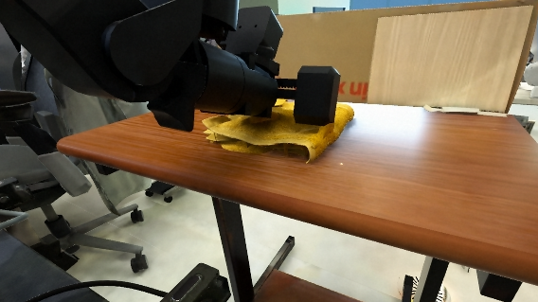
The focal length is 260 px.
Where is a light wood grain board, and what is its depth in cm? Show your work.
Location: (490, 58)
Endpoints: (446, 106), (452, 12)
Size in the image = sqrt((452 - 446)^2 + (106 - 12)^2) = 94 px
Actual size ≈ 14.6 cm
Distance from the camera = focal length * actual size / size in the image = 260 * 14.6 / 94 = 40.4 cm
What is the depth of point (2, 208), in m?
0.251
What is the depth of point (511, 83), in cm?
38.9
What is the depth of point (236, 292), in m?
0.807
